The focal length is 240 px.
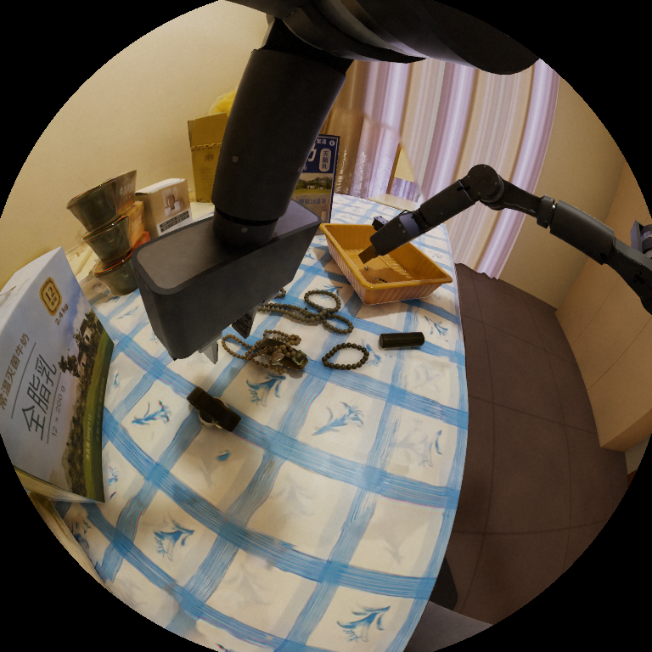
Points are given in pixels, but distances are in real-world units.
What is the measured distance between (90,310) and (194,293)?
33.1 cm

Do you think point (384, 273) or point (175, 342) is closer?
point (175, 342)

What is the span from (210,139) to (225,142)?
976mm

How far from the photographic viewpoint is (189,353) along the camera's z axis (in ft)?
0.481

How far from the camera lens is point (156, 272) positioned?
9.5cm

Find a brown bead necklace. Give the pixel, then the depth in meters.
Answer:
(298, 340), 0.316 meters

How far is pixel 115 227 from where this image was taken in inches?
12.11

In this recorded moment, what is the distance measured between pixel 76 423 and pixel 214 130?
1015mm

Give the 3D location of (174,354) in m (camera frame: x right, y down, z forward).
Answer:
(-0.104, 0.020, 0.139)

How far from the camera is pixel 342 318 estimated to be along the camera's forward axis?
1.305 feet

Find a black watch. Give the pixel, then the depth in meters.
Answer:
(214, 407), 0.241 meters

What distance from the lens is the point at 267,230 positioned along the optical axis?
13.0 cm

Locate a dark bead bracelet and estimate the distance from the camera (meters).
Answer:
(365,357), 0.342 meters

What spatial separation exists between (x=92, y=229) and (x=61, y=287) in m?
0.212

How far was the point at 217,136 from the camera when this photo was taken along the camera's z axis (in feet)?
2.119

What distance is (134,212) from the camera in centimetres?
36.2

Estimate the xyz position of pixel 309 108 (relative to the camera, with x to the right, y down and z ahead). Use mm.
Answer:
(-7, -93, 71)

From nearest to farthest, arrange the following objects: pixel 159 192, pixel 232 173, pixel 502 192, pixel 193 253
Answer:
pixel 232 173 → pixel 193 253 → pixel 502 192 → pixel 159 192

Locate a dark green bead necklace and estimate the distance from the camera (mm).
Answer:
[325, 312], 392 mm

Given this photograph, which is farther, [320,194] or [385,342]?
[320,194]

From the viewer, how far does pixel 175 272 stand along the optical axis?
3.93 inches
